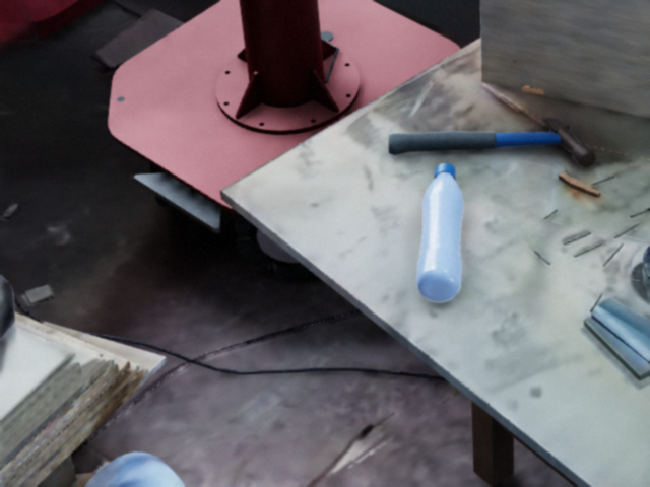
**Question:** Find the depth of the small brown tapered block. Report lengths in centimeters.
**Answer:** 258 cm

**Question:** Width across the light blue bottle seen at (440, 288), please. Report lengths in centimeters.
**Answer:** 5 cm

**Question:** The light blue bottle seen at (440, 288) — depth? Report lengths in centimeters.
**Answer:** 242 cm

**Question:** i need the depth for the small silvery ridged strips
Report lengths in centimeters.
**Answer:** 236 cm

